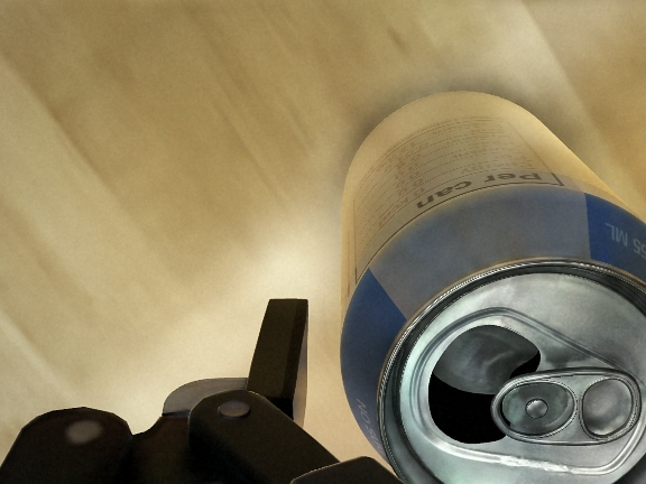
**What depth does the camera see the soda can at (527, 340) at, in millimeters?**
142 millimeters

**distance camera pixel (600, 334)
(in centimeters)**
14.1 centimeters

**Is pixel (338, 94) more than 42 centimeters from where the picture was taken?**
no

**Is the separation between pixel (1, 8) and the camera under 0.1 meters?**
no

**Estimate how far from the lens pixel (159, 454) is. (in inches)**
4.4 inches

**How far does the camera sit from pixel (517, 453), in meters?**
0.149 meters

